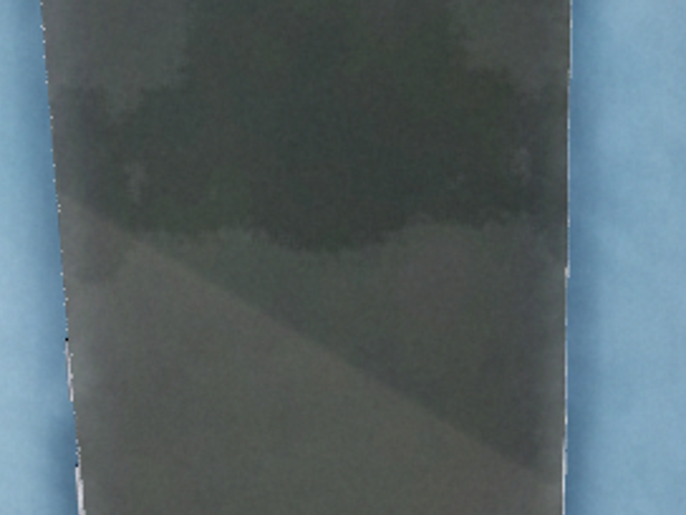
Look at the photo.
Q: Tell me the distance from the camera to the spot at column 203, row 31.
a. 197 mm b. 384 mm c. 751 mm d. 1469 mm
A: a. 197 mm
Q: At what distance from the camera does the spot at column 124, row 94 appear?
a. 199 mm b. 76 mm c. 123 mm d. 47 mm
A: a. 199 mm
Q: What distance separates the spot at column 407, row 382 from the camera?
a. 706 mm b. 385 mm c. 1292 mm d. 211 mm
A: d. 211 mm
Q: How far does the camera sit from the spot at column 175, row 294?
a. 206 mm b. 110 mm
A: a. 206 mm
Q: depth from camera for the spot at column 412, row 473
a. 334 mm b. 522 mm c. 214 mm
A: c. 214 mm
